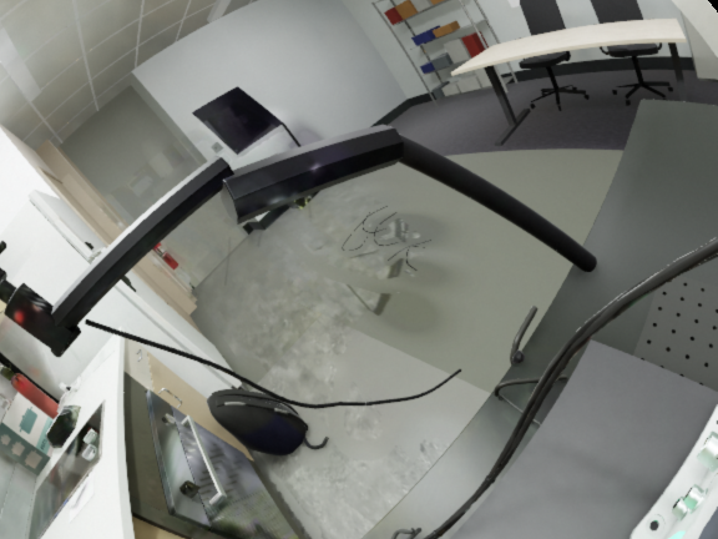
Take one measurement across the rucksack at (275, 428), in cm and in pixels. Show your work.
Real size ≈ 54.4 cm
Edge pixels: (206, 399), (320, 447)
Apparent size = √((320 − 206)² + (447 − 399)²) = 124 px
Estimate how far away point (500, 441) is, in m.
0.322
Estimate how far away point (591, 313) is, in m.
0.338
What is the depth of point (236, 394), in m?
1.480
